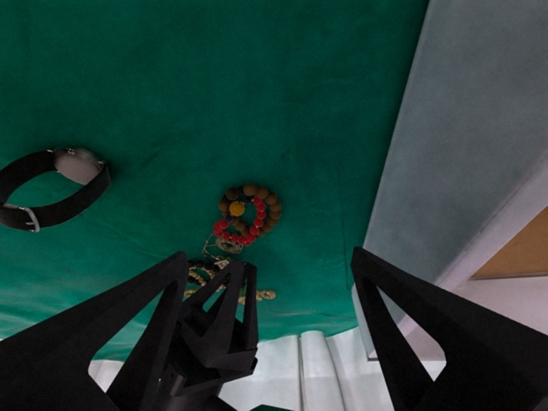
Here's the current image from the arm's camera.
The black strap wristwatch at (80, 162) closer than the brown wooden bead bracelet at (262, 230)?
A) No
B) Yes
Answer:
B
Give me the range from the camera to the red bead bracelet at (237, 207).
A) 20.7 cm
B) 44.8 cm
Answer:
A
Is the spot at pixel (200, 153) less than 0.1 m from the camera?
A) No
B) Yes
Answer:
A
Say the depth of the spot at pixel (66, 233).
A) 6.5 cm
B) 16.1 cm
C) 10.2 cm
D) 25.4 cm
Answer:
D
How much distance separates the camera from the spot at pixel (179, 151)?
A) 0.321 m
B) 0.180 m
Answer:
B
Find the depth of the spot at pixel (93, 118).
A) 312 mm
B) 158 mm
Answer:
B
